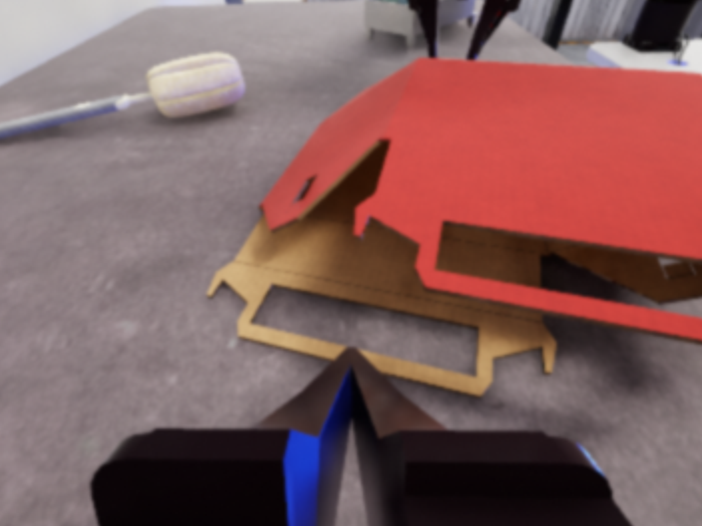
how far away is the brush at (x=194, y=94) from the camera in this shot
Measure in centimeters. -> 38.4
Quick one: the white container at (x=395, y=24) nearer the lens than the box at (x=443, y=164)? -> no
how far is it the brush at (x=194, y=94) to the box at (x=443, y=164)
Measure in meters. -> 0.314
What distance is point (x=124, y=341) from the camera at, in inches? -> 7.9
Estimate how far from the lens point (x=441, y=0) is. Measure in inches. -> 22.3
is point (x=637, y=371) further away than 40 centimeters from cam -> no
